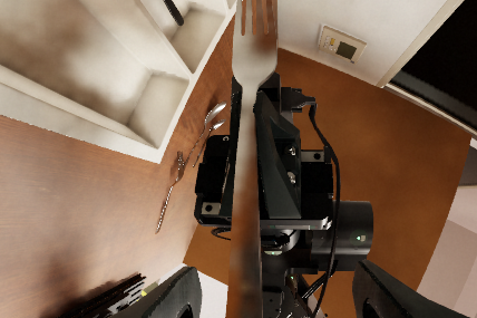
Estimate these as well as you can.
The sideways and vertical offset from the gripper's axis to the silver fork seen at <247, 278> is 1.3cm to the left and 2.5cm down.
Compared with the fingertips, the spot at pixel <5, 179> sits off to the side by 21.6cm to the left.
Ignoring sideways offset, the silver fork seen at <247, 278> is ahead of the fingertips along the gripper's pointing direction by 2.8cm.
